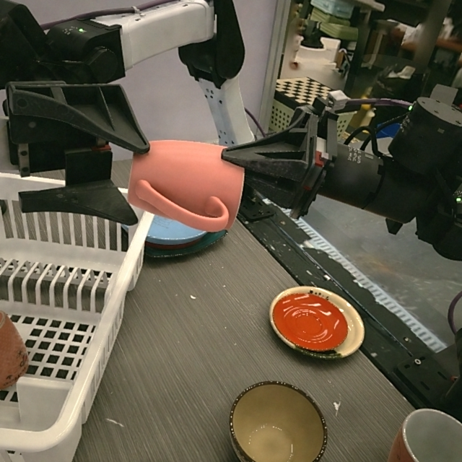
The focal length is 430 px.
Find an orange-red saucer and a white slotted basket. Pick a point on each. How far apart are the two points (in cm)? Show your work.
Orange-red saucer: pixel (315, 315), depth ≈ 70.1 cm
White slotted basket: pixel (43, 406), depth ≈ 46.2 cm
Difference in the image plane ≈ 34.5 cm
Depth difference = 70.1 - 46.2 = 23.9 cm
Straight-line distance = √(difference in the image plane² + depth difference²) = √(34.5² + 23.9²) = 42.0 cm
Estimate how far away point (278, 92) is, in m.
1.268
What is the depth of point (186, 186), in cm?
38.8
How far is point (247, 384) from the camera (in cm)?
59.3
